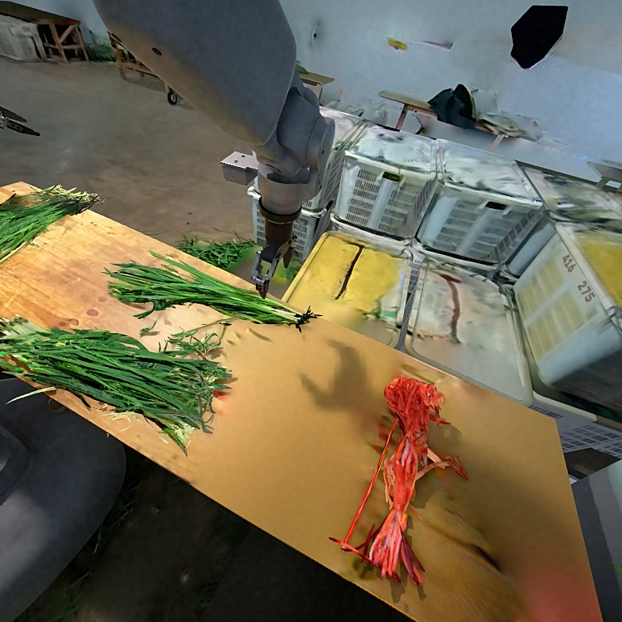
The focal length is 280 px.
(1) What distance is the thin red strand at [366, 496] from the camera at?
Solution: 18.8 in
(2) Quick sanity check: the point at [125, 359] more than 11 in out from the camera? (yes/no)
Solution: Yes
(3) Could you check which is nearer to the camera, the point at [265, 95] or the point at [366, 244]?
Solution: The point at [265, 95]
(4) What's the distance between the thin red strand at [366, 496] and the point at [48, 474]?
Solution: 30.9 in
